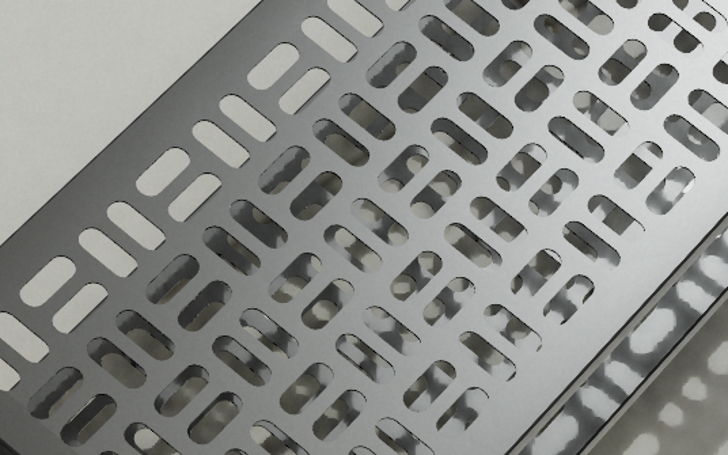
The distance from the camera to the surface at x=397, y=50 is 5.8 feet.
The extra depth of the surface at x=16, y=30 over the surface at x=256, y=241 is 1.0 feet.
Straight-line distance, the surface at x=256, y=241 to the surface at x=713, y=198: 0.7 feet.
The 3D distance between the surface at x=554, y=120 and the surface at x=397, y=50 comes to 0.3 feet.
The estimated depth of the surface at x=713, y=198 from the camera is 5.1 feet.
The depth of the surface at x=554, y=120 is 5.8 feet.
The segment joining the surface at x=287, y=22 and the surface at x=27, y=148 has a length of 0.8 feet.
